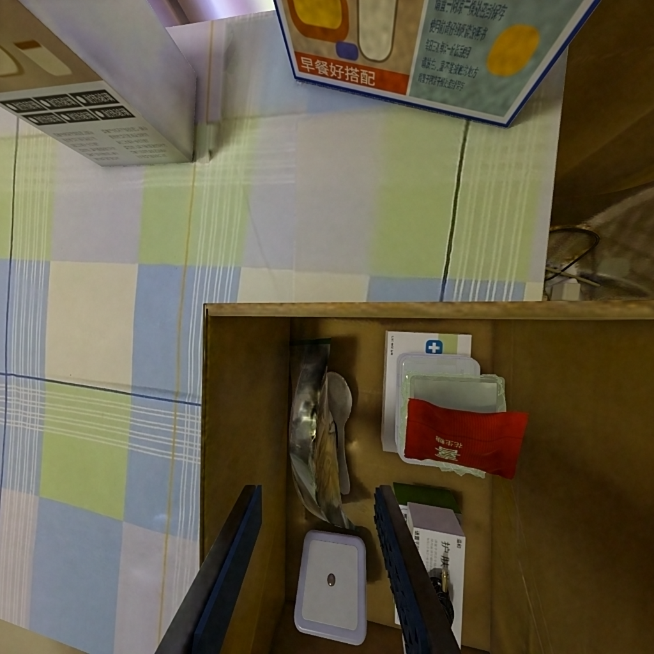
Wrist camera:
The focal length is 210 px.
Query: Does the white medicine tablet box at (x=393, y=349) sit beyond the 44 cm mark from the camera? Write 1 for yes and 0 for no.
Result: 0
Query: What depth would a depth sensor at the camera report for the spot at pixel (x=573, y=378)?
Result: 12.4 cm
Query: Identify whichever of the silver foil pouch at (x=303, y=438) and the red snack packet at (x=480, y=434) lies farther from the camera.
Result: the silver foil pouch
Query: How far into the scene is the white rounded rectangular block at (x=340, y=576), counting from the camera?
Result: 19.4 cm
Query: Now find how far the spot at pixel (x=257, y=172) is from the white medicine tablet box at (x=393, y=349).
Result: 25.1 cm
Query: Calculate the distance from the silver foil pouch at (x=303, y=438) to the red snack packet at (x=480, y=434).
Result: 11.8 cm
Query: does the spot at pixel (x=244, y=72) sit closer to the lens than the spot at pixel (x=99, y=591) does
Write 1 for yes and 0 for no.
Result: 1
